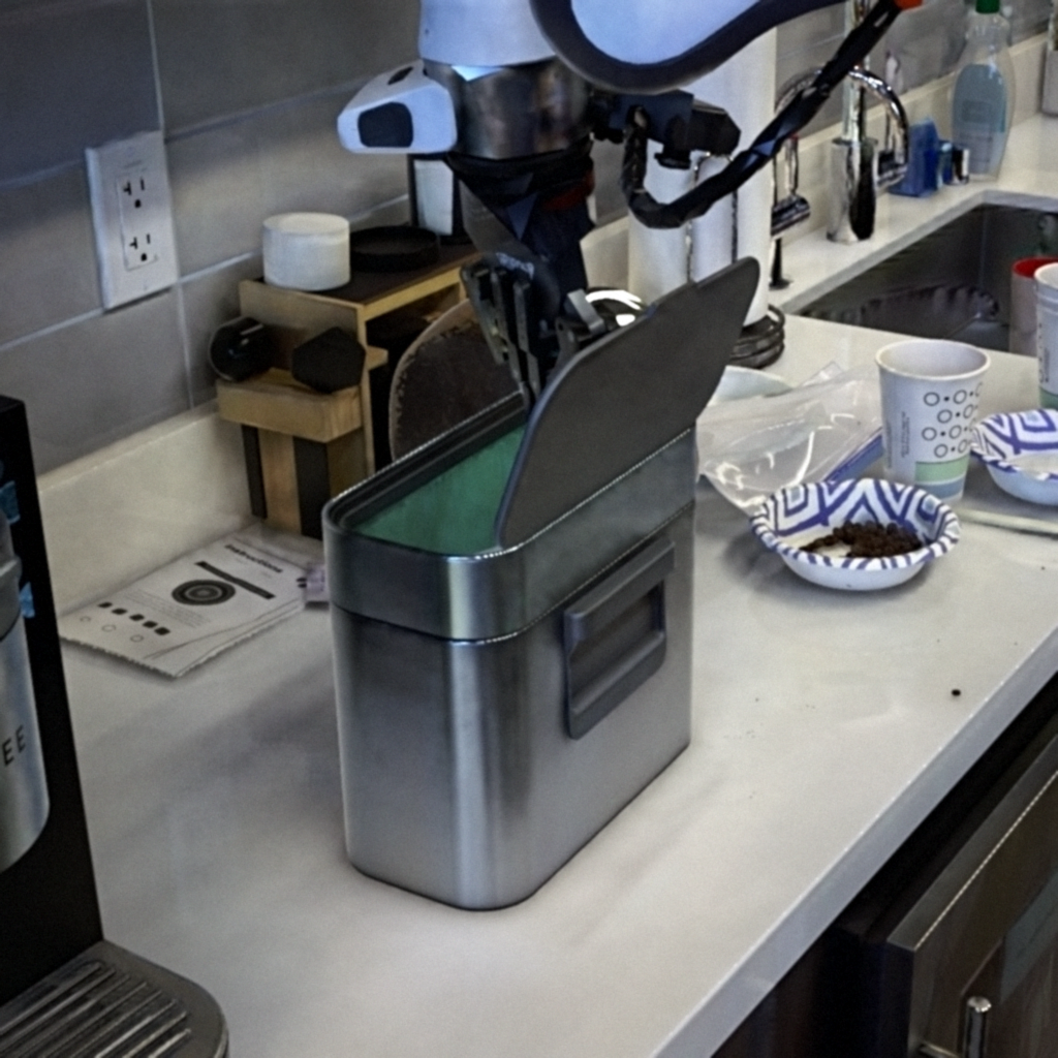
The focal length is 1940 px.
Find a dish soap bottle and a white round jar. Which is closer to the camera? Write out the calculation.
Dish soap bottle: at (993, 82), depth ≈ 237.1 cm
White round jar: at (294, 250), depth ≈ 141.4 cm
Compare the depths: 141.4 < 237.1
Closer: white round jar
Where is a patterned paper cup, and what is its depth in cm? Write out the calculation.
Pixel: (952, 372)
Opposite edges: (881, 408), (974, 428)
Size in pixels = √((974 − 881)² + (428 − 408)²) = 95 px
True size ≈ 7.2 cm
Depth = focal length × true size ÷ size in pixels = 1940 × 7.2 ÷ 95 = 147.0 cm
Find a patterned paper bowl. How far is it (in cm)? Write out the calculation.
Pixel: (791, 527)
Opposite edges: (754, 534), (960, 534)
Size in pixels = 960 − 754 = 206 px
True size ≈ 14.7 cm
Depth = focal length × true size ÷ size in pixels = 1940 × 14.7 ÷ 206 = 138.4 cm
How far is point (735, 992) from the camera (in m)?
1.007
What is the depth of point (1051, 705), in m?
1.349
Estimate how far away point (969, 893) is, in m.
1.160
